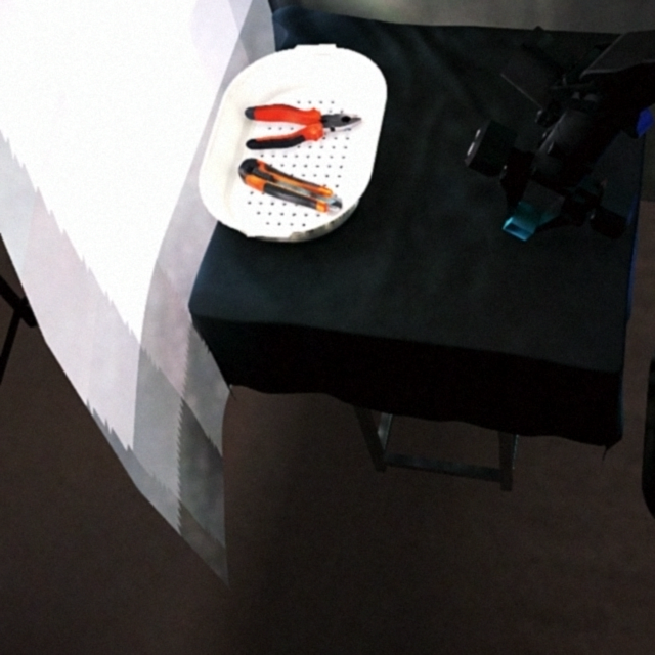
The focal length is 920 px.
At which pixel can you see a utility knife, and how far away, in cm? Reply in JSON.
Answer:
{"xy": [249, 167], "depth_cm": 120.3}

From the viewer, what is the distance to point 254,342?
114.4 centimetres

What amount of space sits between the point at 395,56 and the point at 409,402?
48.6 centimetres

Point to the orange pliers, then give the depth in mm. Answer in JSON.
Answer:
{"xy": [271, 113], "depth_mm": 1235}

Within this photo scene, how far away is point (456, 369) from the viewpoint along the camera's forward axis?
1.081m

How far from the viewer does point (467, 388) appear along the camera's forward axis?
111.1 cm

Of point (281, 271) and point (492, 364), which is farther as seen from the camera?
point (281, 271)

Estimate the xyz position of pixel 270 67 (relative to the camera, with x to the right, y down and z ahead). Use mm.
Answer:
(-78, -356, 1260)

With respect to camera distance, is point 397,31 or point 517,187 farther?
point 397,31

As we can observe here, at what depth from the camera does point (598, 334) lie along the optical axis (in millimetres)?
1017

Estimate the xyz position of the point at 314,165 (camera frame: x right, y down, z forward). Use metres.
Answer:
(-0.017, -0.213, 1.207)

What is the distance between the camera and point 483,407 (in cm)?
114.4

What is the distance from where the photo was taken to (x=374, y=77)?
121.1cm

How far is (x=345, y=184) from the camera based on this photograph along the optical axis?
3.873 feet

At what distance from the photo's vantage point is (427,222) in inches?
44.59

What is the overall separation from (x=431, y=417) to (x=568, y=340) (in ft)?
0.794

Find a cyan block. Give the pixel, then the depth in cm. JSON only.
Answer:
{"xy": [525, 223], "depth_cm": 104.8}

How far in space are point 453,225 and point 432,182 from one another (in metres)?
0.074

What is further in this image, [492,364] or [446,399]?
[446,399]

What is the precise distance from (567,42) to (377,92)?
10.69 inches
